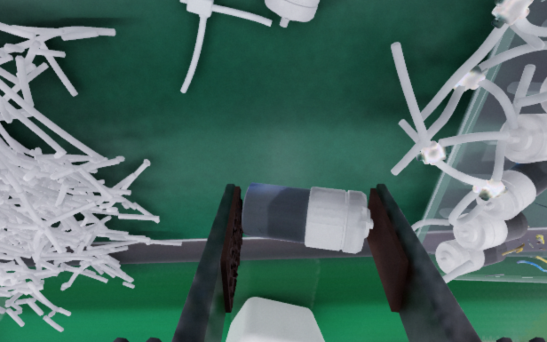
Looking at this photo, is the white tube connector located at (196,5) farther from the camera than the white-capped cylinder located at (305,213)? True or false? True
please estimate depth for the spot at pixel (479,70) 0.180 m
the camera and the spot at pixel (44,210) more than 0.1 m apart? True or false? True
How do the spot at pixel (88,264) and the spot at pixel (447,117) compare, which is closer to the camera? The spot at pixel (447,117)
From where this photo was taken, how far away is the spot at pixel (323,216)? 0.144 m
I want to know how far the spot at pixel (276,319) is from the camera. 0.376 m
